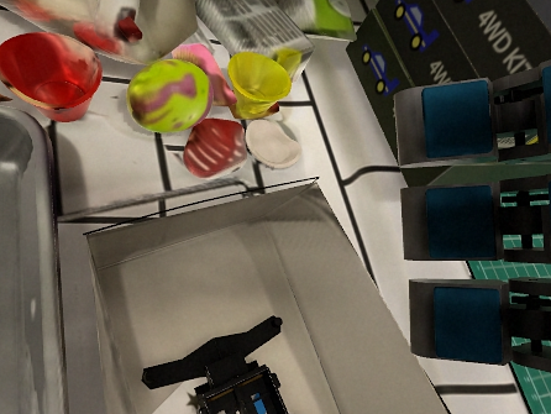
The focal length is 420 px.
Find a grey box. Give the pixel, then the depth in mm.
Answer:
(232, 266), 265 mm

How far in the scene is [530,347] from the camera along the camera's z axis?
0.145 m

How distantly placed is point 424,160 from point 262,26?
0.765ft

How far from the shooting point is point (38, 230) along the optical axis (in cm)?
20.1

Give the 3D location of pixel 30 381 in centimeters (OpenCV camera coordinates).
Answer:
(-11.2, 7.9, 18.5)

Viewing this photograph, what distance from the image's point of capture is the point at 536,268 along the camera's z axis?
0.317 metres

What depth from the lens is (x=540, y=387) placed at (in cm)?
26.7

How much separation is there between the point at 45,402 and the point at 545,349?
190 millimetres

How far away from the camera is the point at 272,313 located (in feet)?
0.853

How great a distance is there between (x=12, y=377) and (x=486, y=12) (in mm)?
313

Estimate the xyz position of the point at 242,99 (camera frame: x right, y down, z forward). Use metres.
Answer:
(-0.025, -0.079, 0.309)

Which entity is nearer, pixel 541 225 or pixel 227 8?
pixel 541 225

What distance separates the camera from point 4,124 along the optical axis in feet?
0.731

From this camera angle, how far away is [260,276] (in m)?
0.269

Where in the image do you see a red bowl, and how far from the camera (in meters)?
(46, 64), 0.272 meters

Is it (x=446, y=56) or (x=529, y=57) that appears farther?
(x=446, y=56)

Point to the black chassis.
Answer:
(216, 366)

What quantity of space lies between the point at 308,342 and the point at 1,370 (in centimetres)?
16.4

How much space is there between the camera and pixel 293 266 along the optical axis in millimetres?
274

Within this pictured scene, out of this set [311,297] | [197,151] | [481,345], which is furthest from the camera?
[197,151]

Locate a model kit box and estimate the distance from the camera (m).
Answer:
[424,58], 0.289 m

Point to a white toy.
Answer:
(120,16)
